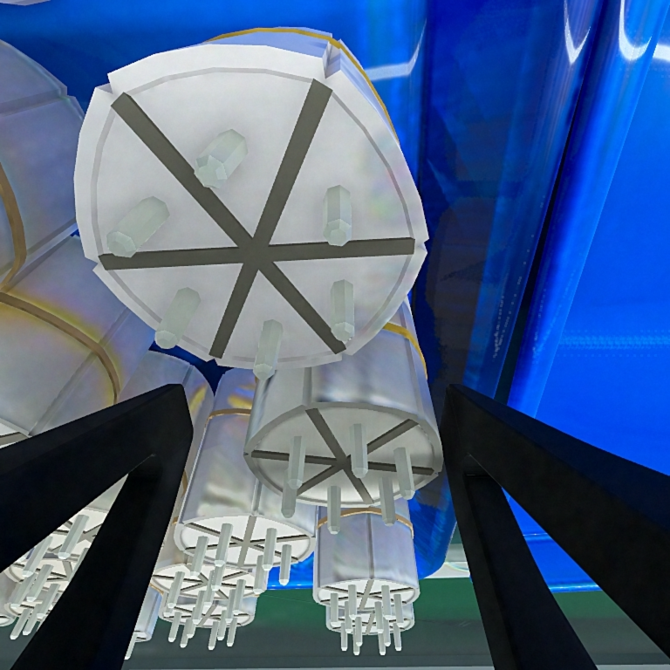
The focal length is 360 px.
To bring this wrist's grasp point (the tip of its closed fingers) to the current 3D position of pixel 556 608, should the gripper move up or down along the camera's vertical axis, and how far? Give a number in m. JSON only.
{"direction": "down", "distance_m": 0.024}

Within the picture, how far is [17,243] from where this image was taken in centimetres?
6.2

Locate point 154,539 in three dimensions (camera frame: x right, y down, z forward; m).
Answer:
(-0.032, 0.036, 0.065)

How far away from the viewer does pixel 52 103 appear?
0.070 meters

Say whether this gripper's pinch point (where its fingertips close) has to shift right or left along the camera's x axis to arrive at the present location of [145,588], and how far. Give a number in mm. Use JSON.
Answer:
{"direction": "left", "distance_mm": 28}

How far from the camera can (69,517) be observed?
4.5 cm

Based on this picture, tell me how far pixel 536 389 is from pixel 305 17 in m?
0.107

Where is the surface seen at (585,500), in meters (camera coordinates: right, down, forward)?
(0.025, 0.016, 0.036)

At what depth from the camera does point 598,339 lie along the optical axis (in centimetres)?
12.7

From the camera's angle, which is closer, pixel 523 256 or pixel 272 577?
pixel 523 256

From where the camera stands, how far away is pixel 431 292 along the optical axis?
4.23 inches

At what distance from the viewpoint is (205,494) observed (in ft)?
0.306

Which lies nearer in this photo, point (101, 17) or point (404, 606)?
point (101, 17)

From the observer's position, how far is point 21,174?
0.062 meters

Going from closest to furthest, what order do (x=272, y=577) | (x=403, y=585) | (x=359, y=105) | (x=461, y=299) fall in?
(x=359, y=105) < (x=461, y=299) < (x=403, y=585) < (x=272, y=577)

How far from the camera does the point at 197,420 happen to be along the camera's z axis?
122 mm

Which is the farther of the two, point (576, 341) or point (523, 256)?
point (576, 341)

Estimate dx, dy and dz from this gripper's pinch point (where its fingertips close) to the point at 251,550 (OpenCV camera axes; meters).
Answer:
(-0.020, 0.046, 0.025)

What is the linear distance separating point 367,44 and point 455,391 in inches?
2.91

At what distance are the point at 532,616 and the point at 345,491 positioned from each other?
3.9cm

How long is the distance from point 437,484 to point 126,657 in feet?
0.537

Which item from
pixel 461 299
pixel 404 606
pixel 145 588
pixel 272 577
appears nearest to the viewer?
pixel 145 588

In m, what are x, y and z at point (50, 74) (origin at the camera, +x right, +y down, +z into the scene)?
(-0.057, -0.052, 0.072)

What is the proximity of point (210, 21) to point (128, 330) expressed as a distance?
0.235 ft

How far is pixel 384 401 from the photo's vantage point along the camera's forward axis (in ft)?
0.201

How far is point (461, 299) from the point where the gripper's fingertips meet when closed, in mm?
50

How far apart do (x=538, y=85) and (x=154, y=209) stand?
0.210ft
